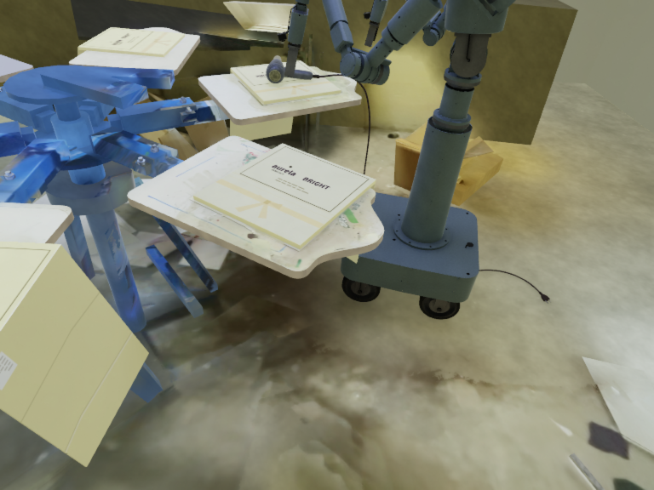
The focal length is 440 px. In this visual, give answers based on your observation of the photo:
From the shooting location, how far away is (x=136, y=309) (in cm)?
178.2

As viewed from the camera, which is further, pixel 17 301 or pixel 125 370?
pixel 125 370

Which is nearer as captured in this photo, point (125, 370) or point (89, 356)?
point (89, 356)

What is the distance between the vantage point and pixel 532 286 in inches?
87.65

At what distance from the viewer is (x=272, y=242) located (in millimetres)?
914

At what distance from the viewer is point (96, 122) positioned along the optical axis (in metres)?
1.404

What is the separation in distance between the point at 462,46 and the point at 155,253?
4.377 feet

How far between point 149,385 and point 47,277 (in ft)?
2.945

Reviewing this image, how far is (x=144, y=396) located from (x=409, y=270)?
108.8 centimetres

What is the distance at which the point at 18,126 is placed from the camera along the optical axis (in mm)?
1231

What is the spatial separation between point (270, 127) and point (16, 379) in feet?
4.857

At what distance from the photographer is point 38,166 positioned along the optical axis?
1.083 meters

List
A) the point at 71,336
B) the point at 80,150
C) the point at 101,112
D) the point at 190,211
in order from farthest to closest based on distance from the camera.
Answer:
1. the point at 101,112
2. the point at 80,150
3. the point at 190,211
4. the point at 71,336

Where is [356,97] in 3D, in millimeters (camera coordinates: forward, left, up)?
(1558, -103, 520)

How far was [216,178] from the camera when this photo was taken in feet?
3.573

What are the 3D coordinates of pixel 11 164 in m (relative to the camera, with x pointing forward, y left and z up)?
(1.080, 0.769, 0.196)

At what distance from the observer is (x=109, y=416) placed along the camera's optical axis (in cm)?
93.8
